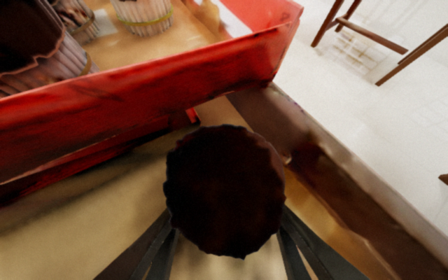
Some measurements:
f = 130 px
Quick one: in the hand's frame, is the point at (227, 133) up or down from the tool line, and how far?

5.1 cm up

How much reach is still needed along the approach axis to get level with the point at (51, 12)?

2.4 cm

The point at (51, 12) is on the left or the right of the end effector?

left

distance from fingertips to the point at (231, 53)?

9.2 cm

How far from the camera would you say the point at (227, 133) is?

8.0 cm

